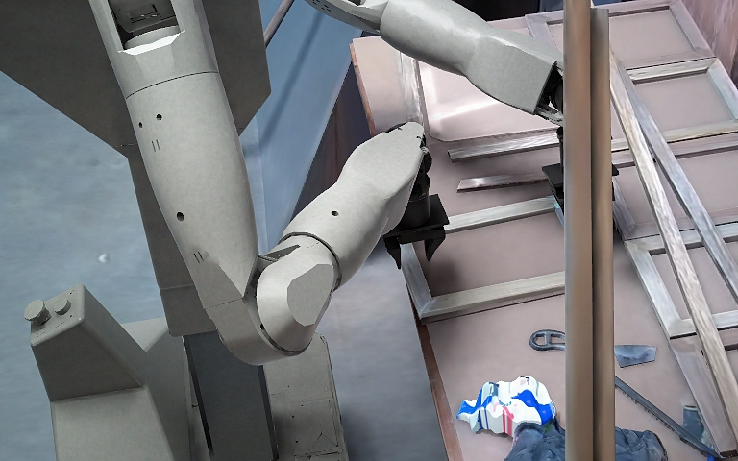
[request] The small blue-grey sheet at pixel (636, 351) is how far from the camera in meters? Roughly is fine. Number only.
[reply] 2.0
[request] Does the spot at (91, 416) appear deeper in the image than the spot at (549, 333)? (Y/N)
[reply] Y.
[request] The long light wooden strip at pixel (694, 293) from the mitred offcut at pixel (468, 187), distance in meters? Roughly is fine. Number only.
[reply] 0.4
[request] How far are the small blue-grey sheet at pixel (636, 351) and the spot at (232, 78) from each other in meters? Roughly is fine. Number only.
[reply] 0.7
